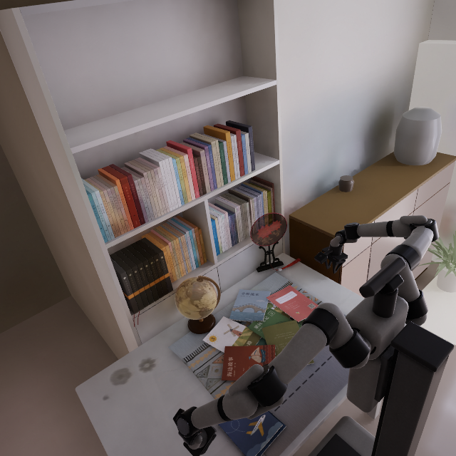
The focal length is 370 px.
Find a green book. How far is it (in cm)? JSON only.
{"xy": [271, 320], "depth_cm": 174.9}
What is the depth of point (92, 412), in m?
1.484
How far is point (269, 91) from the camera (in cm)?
175.4
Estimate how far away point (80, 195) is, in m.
1.309
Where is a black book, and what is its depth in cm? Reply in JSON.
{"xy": [139, 281], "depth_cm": 159.6}
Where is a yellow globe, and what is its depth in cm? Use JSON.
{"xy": [196, 305], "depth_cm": 163.1}
